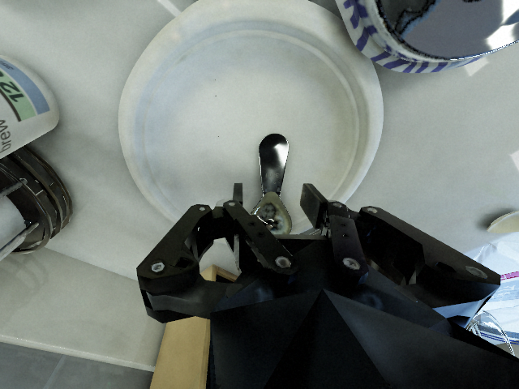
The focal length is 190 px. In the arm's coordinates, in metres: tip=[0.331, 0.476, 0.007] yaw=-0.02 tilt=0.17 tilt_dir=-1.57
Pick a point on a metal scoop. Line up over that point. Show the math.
Metal scoop: at (275, 148)
Where the gripper would land: (266, 177)
Gap right in the picture ≈ 0.006 m
Gap up in the picture ≈ 0.027 m
Picture right, in the arm's axes = (cos(yaw), sin(yaw)) = (cos(-0.02), sin(-0.02)) = (1.000, -0.020)
Picture up, in the arm's axes = (-sin(yaw), cos(yaw)) = (0.020, 1.000)
Move = gap right × picture right + gap up × picture up = 0.006 × (1.000, -0.020) + 0.027 × (0.020, 1.000) = (0.007, 0.027) m
Goal = tip + move = (0.331, 0.476) + (0.007, 0.027) = (0.338, 0.503) m
Distance to move = √(0.007² + 0.027²) = 0.028 m
Lined up to begin with (within 0.02 m)? 0.028 ≥ 0.02, so no
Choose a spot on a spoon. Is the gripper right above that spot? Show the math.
Spoon: at (516, 222)
Where the gripper would land: (266, 177)
Gap right in the picture ≈ 0.313 m
Gap up in the picture ≈ -0.067 m
Picture right, in the arm's axes = (cos(yaw), sin(yaw)) = (cos(-0.02), sin(-0.02)) = (1.000, -0.020)
Picture up, in the arm's axes = (-sin(yaw), cos(yaw)) = (0.020, 1.000)
Move = gap right × picture right + gap up × picture up = 0.313 × (1.000, -0.020) + (-0.067) × (0.020, 1.000) = (0.312, -0.073) m
Goal = tip + move = (0.331, 0.476) + (0.312, -0.073) = (0.643, 0.403) m
Distance to move = √(0.312² + (-0.073)²) = 0.320 m
Lined up (within 0.02 m)? 0.320 ≥ 0.02, so no
